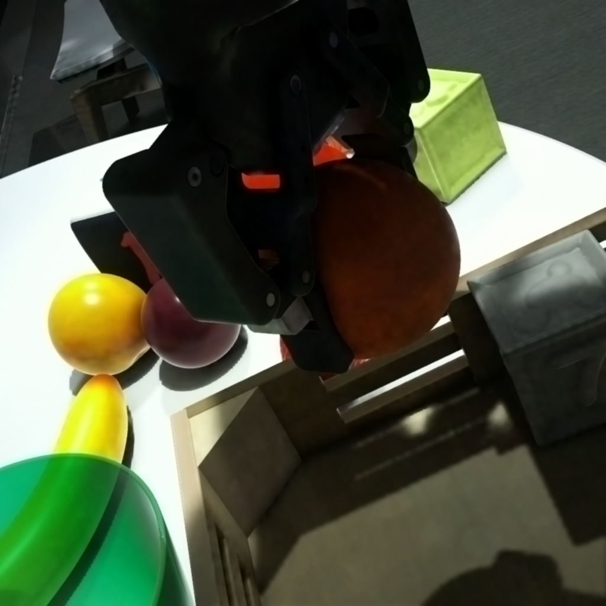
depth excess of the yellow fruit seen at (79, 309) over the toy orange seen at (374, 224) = 23 centimeters.
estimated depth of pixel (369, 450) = 43 centimeters.
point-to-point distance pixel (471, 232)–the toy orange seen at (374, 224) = 23 centimeters.
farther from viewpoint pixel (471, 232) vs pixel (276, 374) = Pixel (471, 232).
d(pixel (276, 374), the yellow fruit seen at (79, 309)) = 17 centimeters.
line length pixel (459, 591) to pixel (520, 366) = 9 centimeters.
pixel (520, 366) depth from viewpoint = 37 centimeters.
